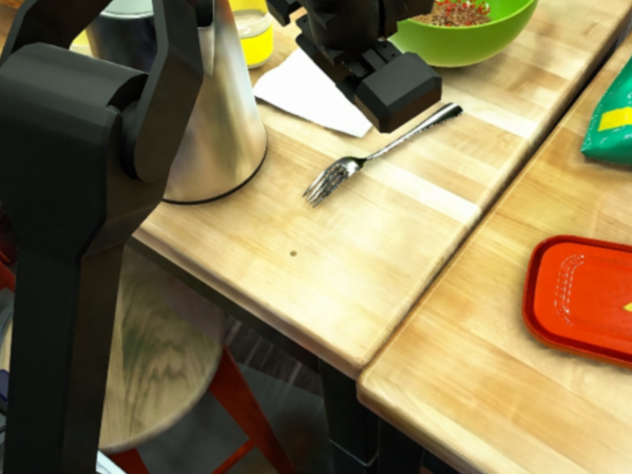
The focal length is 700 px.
What's the straight distance from pixel 214,71 over to the red tray @ 579,276 (centimetres)? Just the number.

36.7

At what distance from the camera does the metal fork @ 448,113 appear (centimetres)? Just the number.

75.7

From where this photo was taken, how far away is pixel 84,156 (centimetres)? Just the number.

28.8

